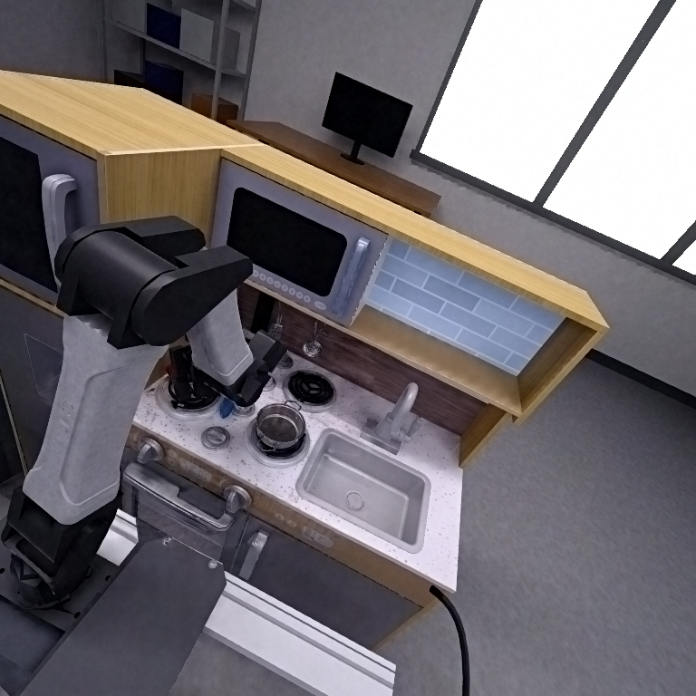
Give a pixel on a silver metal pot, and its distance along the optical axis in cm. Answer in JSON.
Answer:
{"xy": [276, 419], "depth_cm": 76.1}

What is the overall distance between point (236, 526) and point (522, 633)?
111.6 centimetres

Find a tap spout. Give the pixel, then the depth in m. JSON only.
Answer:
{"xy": [401, 407], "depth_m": 0.689}

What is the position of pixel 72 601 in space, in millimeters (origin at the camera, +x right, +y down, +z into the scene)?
(-305, 281, 405)

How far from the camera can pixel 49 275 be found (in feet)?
1.823

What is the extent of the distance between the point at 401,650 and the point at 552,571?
0.757 metres

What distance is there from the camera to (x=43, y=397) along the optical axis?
0.740 metres

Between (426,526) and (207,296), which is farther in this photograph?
(426,526)

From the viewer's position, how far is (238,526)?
0.745 metres

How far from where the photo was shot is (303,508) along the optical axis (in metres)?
0.652

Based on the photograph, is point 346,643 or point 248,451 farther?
point 248,451

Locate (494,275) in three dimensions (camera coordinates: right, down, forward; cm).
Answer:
(23.0, -11.5, 57.4)

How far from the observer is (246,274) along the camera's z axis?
1.144 feet

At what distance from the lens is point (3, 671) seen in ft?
1.440

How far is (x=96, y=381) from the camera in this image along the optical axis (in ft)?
0.954

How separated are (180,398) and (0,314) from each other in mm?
352

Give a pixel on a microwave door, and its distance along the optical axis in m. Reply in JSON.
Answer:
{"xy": [327, 268], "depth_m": 0.665}

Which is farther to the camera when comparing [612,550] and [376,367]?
[612,550]

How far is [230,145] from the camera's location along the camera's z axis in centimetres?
64.0

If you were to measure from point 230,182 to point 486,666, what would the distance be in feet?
4.879
